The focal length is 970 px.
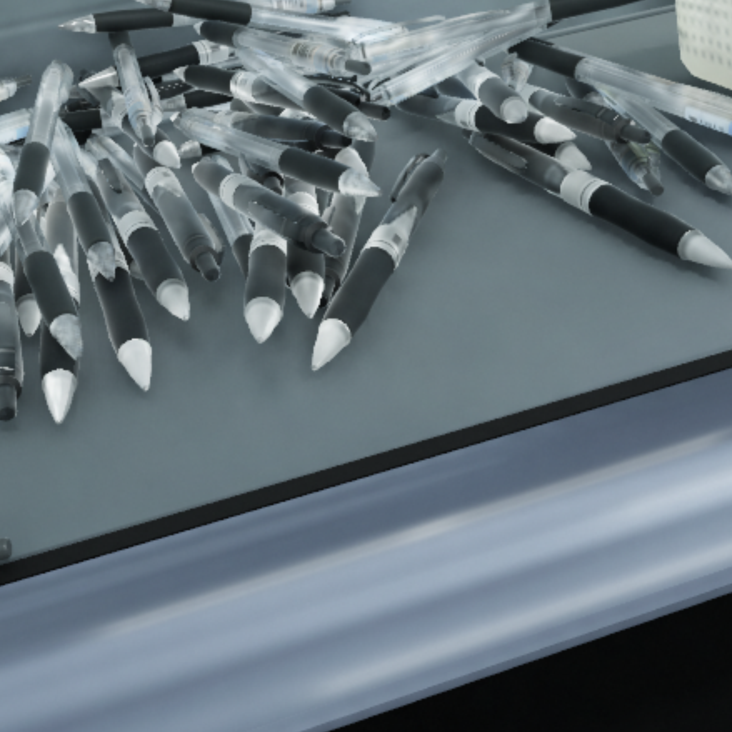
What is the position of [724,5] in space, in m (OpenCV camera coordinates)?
(0.133, -0.134, 0.353)

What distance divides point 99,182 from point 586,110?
0.560 feet

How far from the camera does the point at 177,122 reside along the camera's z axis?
362 millimetres

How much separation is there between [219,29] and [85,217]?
0.410 feet

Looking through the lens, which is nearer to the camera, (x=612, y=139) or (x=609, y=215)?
(x=609, y=215)

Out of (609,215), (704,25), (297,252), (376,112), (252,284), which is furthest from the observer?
(704,25)

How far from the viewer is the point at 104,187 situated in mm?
326

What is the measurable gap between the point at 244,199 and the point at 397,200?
0.164 feet

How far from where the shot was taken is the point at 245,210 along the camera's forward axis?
28.1 cm

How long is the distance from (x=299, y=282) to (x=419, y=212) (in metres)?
0.070

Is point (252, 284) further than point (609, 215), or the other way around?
point (609, 215)

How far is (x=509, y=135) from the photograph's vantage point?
1.070 ft

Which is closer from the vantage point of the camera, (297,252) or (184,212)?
(297,252)

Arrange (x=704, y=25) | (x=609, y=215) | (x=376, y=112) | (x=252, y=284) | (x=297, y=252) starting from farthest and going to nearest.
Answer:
(x=704, y=25), (x=376, y=112), (x=609, y=215), (x=297, y=252), (x=252, y=284)

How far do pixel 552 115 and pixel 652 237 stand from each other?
0.101 m

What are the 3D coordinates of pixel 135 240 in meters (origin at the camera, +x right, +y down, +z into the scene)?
(-0.068, -0.037, 0.280)

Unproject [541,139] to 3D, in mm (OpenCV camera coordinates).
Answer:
(57, -74, 310)

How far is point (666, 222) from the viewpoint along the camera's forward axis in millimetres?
264

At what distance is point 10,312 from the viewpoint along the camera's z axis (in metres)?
0.270

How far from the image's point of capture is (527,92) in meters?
0.368

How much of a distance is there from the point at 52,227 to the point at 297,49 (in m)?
0.100

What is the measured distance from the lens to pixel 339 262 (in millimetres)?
272

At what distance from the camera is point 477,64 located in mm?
370
